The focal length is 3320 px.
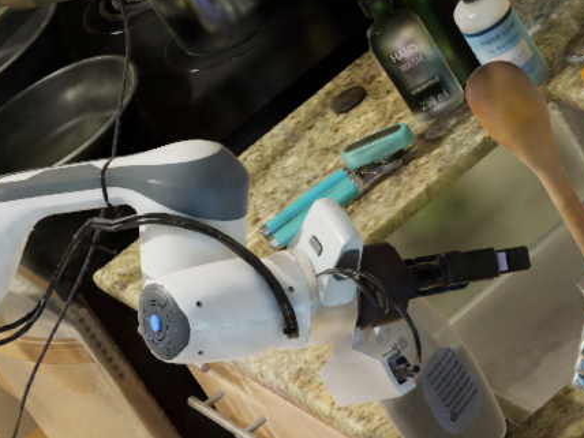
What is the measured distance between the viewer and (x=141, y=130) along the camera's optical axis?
4261mm

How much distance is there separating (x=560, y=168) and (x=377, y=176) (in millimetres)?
755

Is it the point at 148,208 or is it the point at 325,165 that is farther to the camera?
the point at 325,165

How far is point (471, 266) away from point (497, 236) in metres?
0.89

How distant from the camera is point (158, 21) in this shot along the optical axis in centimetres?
451.7

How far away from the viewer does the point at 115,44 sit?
178.45 inches

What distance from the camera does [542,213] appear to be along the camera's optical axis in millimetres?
3840

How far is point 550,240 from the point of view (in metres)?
3.85

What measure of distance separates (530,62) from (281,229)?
343 mm

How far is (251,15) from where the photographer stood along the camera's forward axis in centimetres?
429.3

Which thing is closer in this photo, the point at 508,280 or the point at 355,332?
the point at 355,332

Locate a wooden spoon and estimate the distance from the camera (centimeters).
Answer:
(501, 101), 307.2 centimeters

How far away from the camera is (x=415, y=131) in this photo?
388.6cm

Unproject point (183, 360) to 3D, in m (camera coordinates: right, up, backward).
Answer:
(-0.094, -0.123, -2.879)

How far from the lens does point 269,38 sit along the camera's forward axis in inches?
168.45

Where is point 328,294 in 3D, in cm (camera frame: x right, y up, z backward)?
(3.2, -6.5, -289.7)

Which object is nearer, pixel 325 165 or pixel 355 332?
pixel 355 332

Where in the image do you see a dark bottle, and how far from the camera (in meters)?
(392, 45), 3.836 meters

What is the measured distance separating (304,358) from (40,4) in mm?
502
